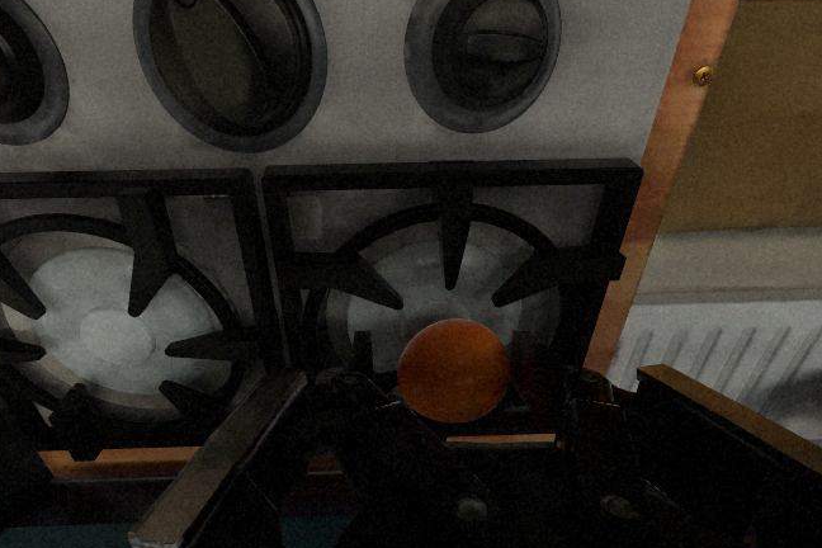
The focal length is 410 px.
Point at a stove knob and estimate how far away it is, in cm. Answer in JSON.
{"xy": [478, 36], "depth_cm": 11.1}
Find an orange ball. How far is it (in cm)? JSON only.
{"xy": [469, 364], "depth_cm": 14.5}
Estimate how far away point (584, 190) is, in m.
0.16
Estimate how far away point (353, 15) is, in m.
0.13
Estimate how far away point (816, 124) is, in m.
0.25
